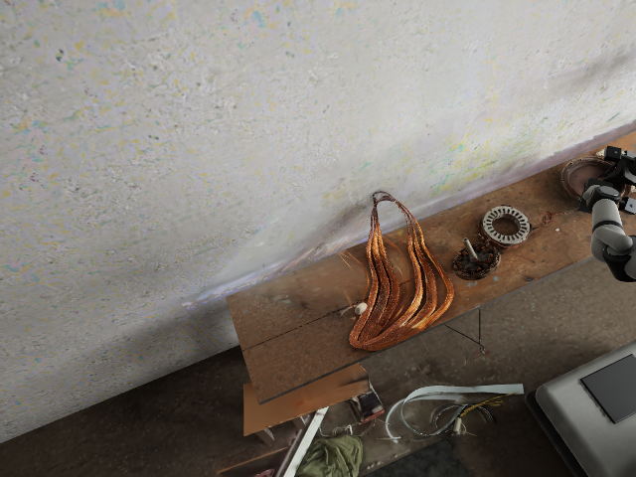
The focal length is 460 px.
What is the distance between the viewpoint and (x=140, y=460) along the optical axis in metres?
1.686

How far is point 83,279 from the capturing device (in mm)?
1254

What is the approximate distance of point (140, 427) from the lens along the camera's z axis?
1751 millimetres

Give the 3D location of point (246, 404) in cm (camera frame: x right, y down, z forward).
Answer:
(-22.9, 53.5, 149.3)

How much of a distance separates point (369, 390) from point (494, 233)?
0.628m

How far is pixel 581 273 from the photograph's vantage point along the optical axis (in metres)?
1.886

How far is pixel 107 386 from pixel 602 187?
1767mm

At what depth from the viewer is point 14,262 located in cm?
111.8

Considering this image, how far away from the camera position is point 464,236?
1.468 meters

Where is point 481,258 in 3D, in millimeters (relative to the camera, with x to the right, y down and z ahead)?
(477, 60, 1356)

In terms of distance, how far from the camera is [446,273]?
1.402 m

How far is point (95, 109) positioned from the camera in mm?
899

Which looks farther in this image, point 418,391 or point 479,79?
point 418,391

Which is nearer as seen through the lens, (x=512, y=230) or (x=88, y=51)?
(x=88, y=51)

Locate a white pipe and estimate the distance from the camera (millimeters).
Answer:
[300, 454], 1604 millimeters

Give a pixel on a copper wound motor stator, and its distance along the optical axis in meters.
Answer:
[471,258], 1.355 meters

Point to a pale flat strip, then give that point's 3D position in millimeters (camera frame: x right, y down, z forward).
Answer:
[513,388], at (699, 536, 1663)

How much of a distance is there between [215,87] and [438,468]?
4.517 feet

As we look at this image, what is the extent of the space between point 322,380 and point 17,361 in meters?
0.943

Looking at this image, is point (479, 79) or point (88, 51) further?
point (479, 79)

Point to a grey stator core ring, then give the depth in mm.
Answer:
(487, 236), 1435 mm
